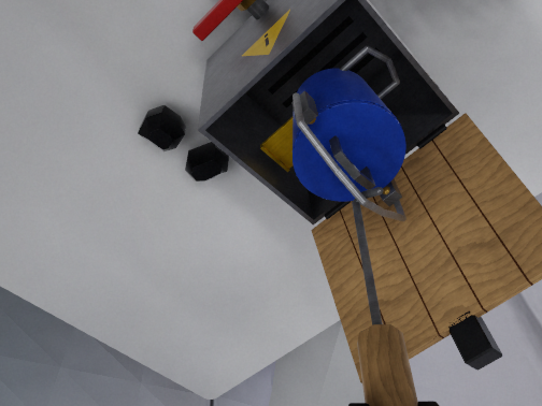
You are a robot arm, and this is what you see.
Measured point to point, the blue container seen at (317, 93) and the spot at (440, 160) are 9.1 cm apart.
Of the blue container seen at (317, 93) and the stone seen at (167, 131), the more distant from the viewpoint is the stone.
The photo places the spot at (419, 232) at a depth of 31.4 cm.
Comparing the spot at (1, 164) and the spot at (212, 103), the smaller distance from the camera belongs to the spot at (212, 103).
For the spot at (52, 155) versus the spot at (440, 160), the deeper object is the spot at (52, 155).
The camera is separated from the spot at (405, 212) by 32.8 cm.
